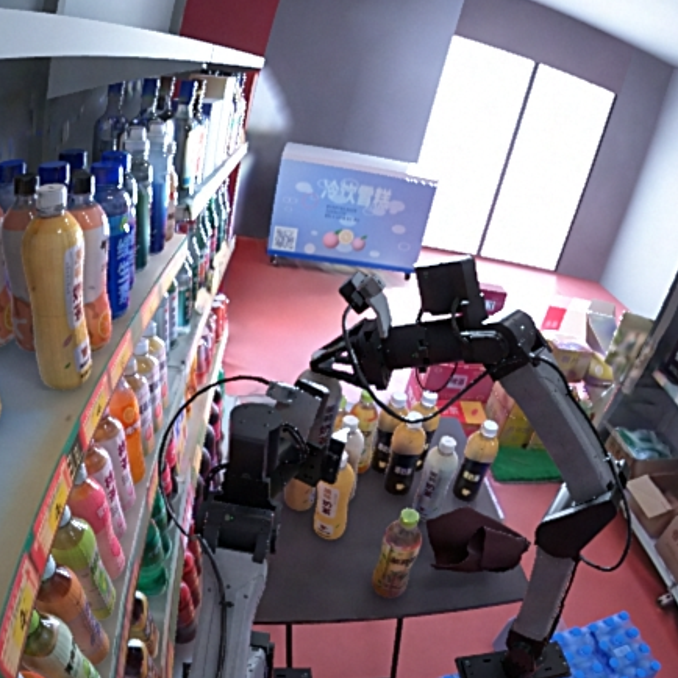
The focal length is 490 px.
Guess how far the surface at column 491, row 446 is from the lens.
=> Approximately 38.2 in.
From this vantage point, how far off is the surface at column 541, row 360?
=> Approximately 19.5 in.
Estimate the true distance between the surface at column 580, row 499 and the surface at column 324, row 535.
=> Approximately 22.2 in.
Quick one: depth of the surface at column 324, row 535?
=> Approximately 36.5 in.
